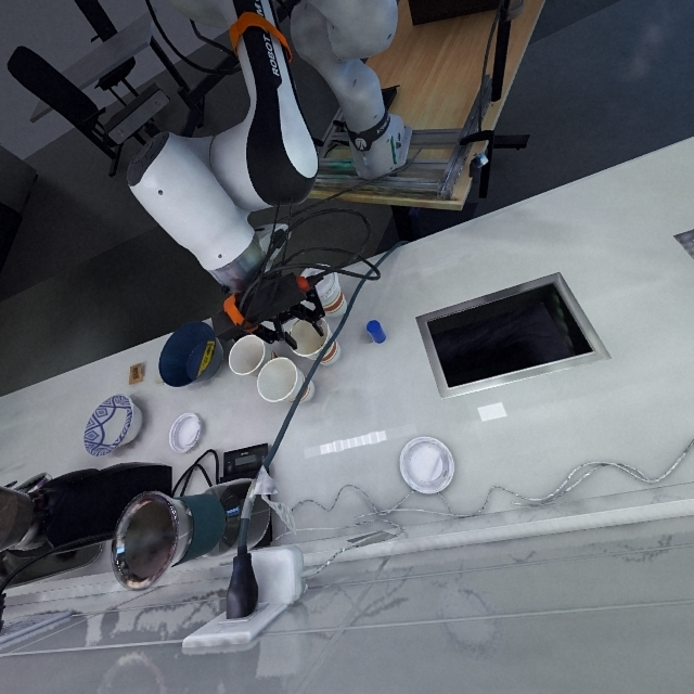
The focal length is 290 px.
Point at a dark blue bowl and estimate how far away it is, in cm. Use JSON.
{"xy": [174, 370], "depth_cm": 77.0}
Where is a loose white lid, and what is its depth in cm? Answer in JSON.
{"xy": [431, 455], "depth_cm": 53.2}
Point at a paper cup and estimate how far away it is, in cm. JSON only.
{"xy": [273, 386], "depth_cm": 61.5}
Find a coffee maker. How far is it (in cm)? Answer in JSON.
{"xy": [135, 542], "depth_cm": 41.3}
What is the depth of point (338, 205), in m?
2.108
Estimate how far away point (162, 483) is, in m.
0.665
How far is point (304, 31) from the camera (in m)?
0.636
